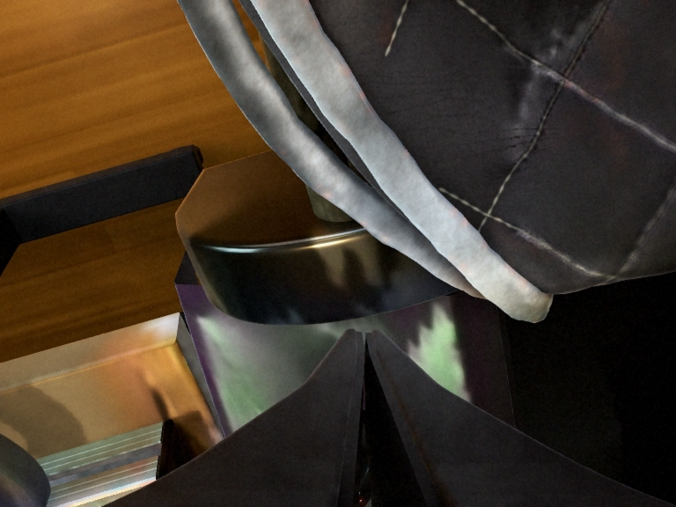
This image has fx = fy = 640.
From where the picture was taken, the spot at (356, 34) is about 13.2 cm away.
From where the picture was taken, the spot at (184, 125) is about 107.2 cm away.
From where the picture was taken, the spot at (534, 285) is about 15.5 cm away.
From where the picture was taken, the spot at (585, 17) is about 13.5 cm away.
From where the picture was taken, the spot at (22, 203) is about 98.0 cm away.
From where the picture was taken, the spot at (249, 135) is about 109.5 cm away.
